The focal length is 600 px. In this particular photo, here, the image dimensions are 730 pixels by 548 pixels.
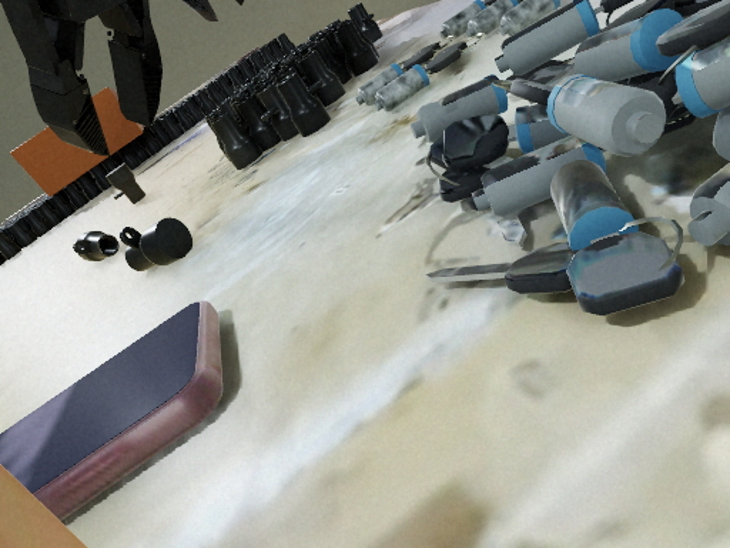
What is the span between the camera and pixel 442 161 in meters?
0.200

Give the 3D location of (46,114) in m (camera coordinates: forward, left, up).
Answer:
(0.398, 0.213, 0.106)

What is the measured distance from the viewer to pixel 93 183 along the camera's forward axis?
1029 mm

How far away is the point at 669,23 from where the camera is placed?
14.8 cm

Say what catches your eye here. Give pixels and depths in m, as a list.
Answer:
- grey cylinder (646, 43): 0.148 m
- phone (160, 384): 0.190 m
- black stepped cylinder (103, 244): 0.508 m

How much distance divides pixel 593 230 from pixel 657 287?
0.025 metres

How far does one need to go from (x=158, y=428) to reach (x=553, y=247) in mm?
123

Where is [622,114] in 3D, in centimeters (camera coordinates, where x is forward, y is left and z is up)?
(12.3, -5.3, 3.3)

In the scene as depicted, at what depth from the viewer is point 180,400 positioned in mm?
176

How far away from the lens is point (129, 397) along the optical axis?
196 millimetres

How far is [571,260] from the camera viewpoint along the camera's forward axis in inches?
5.13

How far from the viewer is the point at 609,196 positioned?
0.135 m

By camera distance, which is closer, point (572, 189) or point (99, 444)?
point (572, 189)

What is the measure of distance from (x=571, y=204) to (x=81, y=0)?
0.335 m

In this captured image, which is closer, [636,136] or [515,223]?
[636,136]

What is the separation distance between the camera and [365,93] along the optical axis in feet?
1.309

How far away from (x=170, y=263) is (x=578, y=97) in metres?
0.285
